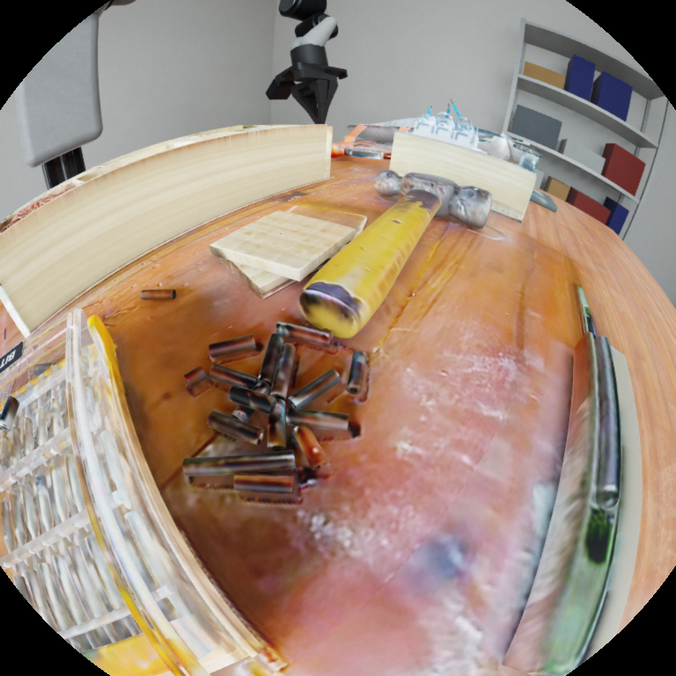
**Question:** Can you tell me whether the spot at (261, 214) or the wooden compartment box seen at (197, 169) is closer to the camera?
**Answer:** The wooden compartment box seen at (197, 169)

**Question:** Can you tell me whether the long narrow block seen at (605, 391) or the ball peen hammer seen at (373, 253) is closer to the camera?
**Answer:** The long narrow block

**Question:** Can you tell me whether the wooden block seen at (275, 250) or the spot at (415, 425) is closer to the camera?
**Answer:** The spot at (415, 425)

**Question:** Can you tell me whether the spot at (549, 301) or the spot at (341, 418) is closer to the camera?
**Answer:** The spot at (341, 418)

